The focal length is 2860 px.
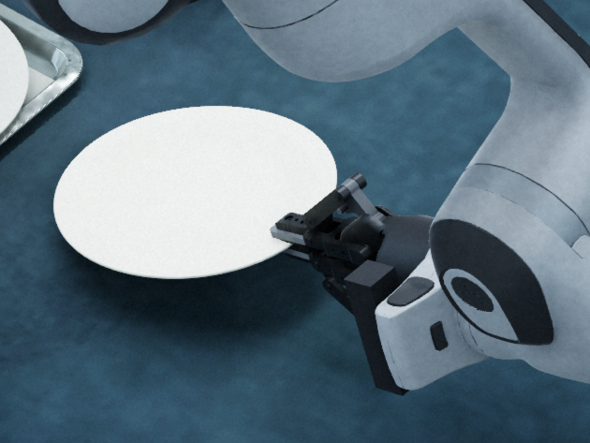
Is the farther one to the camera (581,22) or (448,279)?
(581,22)

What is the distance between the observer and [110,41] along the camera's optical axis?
5.112ft

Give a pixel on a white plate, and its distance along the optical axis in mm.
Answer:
[213,203], 2121 mm

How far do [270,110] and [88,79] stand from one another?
147mm

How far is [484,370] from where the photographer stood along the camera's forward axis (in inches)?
81.12

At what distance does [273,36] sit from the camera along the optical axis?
1.656m

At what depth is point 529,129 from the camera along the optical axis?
71.36 inches

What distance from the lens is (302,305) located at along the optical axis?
2098mm

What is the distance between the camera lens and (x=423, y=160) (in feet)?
7.247

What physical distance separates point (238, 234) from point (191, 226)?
0.038 metres

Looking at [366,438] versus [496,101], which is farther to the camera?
[496,101]

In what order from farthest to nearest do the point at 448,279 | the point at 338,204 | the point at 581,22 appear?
1. the point at 581,22
2. the point at 338,204
3. the point at 448,279

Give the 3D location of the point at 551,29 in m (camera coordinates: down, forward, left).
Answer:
(-0.120, 1.783, -0.160)

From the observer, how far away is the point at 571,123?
180.9 centimetres

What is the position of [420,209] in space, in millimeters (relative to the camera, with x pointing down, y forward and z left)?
(-9, 2172, -96)

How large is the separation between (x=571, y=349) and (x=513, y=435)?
0.198 meters

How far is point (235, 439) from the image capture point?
6.585 feet

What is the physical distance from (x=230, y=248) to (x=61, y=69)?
269mm
